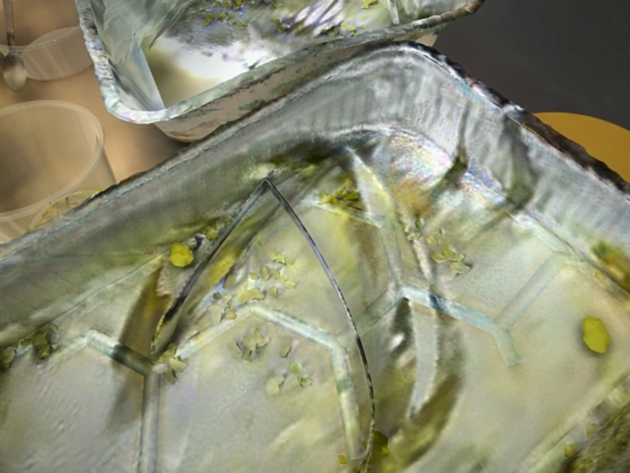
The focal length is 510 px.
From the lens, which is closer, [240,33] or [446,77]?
[446,77]

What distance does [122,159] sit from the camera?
0.431m

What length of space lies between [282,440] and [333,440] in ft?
0.094

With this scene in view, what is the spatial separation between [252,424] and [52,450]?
0.116m

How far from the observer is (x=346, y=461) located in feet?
0.916

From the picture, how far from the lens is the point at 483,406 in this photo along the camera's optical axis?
29.1 cm

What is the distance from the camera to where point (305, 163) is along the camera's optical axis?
0.402 m

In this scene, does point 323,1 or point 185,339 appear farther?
point 323,1

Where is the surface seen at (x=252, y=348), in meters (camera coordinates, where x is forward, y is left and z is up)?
(0.320, 0.039, -0.070)

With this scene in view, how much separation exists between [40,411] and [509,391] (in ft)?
0.916

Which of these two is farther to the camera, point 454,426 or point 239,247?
point 239,247

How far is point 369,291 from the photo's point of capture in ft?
1.112

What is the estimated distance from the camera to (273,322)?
0.331 meters

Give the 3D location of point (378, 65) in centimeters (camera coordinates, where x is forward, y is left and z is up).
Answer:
(40.0, -5.0, 13.3)

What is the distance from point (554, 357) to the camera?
0.996ft

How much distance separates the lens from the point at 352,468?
27.8cm

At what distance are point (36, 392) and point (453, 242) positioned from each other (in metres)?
0.286
